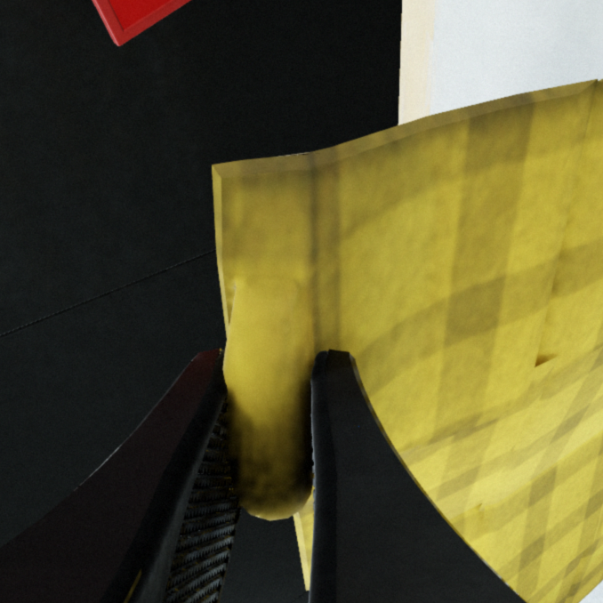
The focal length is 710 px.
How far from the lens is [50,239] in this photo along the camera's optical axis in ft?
2.490

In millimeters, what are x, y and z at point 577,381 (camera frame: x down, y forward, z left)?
(23, 197, -79)

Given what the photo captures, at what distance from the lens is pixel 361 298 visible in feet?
0.390

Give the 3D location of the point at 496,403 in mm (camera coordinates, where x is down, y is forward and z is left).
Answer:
(25, 169, -47)

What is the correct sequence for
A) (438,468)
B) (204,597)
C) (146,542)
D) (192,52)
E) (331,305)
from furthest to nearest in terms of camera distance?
(192,52), (438,468), (331,305), (204,597), (146,542)

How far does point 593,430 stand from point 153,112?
24.57 inches

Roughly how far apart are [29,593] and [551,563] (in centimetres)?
28.4

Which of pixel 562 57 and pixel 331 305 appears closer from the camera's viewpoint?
pixel 331 305

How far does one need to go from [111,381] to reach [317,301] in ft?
2.746

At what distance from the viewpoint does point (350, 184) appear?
0.352 feet

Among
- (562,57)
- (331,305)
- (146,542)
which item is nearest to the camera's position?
(146,542)

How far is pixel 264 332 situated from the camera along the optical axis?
0.317 feet

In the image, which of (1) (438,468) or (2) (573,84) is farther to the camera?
(1) (438,468)

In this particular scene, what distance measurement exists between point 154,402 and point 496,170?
2.898 feet

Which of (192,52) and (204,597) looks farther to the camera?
(192,52)

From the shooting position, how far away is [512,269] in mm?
145

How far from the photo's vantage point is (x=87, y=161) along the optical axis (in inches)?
29.25

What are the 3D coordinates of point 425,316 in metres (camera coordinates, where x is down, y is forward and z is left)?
(0.003, 0.138, -0.024)

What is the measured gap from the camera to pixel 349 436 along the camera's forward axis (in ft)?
0.274

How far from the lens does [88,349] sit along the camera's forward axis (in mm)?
856

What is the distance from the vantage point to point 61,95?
69.5 centimetres

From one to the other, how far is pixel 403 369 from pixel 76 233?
69.0 centimetres

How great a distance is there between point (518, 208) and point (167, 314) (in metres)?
0.799
